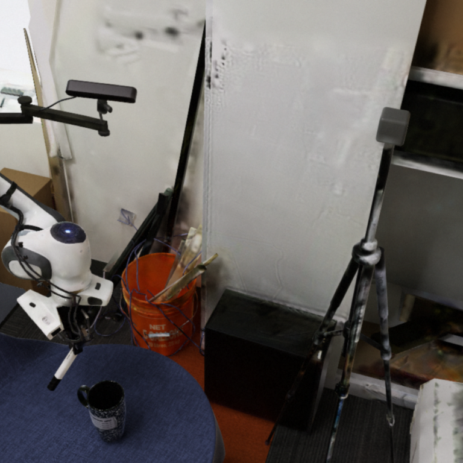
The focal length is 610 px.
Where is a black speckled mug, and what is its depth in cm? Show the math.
Location: (105, 410)
Edges: (91, 417), (124, 399)
Apparent span = √((124 − 91)² + (417 − 399)²) = 38 px
True span ≈ 9.3 cm
Distance = focal length × true span / apparent span = 610 × 9.3 / 38 = 149.3 cm
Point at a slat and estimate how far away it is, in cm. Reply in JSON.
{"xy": [168, 295], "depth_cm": 239.1}
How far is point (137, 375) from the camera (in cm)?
169.5
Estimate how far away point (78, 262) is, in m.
1.26
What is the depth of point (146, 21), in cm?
211.8
